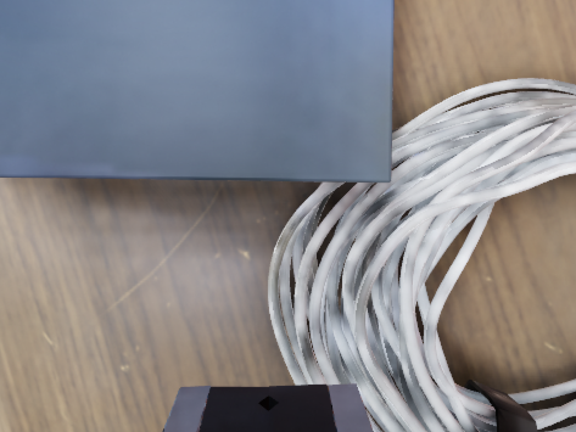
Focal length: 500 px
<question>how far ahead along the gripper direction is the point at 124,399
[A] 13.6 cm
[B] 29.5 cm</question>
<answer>A</answer>
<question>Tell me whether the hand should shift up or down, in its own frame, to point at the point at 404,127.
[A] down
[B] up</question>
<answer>B</answer>
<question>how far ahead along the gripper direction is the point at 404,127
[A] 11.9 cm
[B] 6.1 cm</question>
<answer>A</answer>
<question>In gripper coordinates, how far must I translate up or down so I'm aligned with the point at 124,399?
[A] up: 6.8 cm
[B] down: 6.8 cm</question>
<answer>B</answer>
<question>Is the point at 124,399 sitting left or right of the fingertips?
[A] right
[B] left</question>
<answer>B</answer>
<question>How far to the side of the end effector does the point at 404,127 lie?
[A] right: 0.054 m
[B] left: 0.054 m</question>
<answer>A</answer>
